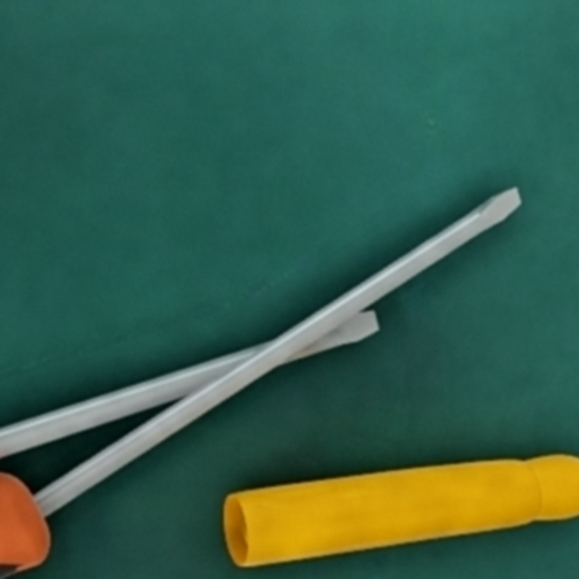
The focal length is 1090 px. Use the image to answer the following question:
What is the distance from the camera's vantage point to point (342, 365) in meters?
0.288

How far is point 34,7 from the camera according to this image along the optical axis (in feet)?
0.843

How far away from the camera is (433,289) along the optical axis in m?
0.298

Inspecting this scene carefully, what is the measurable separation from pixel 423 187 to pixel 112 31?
0.092 metres

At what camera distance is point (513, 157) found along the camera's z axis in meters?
0.307

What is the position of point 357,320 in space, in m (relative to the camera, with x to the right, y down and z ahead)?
(0.017, 0.008, 0.284)

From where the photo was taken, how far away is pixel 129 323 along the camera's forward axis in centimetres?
26.6

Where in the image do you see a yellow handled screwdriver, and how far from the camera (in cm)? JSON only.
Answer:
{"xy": [389, 521], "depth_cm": 27.3}

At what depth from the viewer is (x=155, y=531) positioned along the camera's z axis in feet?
0.880

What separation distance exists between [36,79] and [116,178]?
0.098ft

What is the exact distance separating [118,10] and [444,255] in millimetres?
103

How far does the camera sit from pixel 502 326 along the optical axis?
1.003 feet

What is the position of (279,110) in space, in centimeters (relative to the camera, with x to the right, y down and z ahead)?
(-0.3, -4.5, 28.1)

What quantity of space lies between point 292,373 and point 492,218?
66 mm

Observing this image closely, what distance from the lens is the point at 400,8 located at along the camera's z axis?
0.294 m
